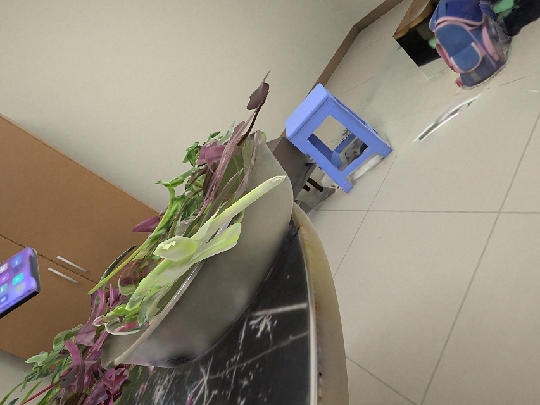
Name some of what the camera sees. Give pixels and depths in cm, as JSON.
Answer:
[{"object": "blue plastic stool", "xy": [322, 158], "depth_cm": 169.1}, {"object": "green stalk", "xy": [271, 184], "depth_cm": 16.0}, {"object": "salad greens", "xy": [234, 154], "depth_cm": 25.1}]

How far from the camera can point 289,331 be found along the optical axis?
179 millimetres

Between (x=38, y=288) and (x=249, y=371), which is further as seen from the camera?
(x=38, y=288)

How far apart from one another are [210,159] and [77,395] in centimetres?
26.3

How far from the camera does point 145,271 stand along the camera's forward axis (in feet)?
1.084

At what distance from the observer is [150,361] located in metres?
0.228

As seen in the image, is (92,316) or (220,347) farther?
(92,316)

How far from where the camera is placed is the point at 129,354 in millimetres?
203

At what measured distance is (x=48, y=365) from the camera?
0.380 meters

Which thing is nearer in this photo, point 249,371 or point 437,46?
point 249,371

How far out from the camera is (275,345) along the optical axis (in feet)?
0.598

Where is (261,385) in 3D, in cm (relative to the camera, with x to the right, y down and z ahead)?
(-0.5, 9.6, 17.2)

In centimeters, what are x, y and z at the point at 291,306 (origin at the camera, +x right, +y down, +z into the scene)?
(1.3, 6.1, 19.2)

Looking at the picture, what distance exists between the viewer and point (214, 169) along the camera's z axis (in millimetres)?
238

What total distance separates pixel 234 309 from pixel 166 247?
0.286 ft

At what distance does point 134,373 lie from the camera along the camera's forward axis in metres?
0.365

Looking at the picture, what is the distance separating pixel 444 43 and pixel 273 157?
156.0 centimetres

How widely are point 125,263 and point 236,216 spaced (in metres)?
0.206
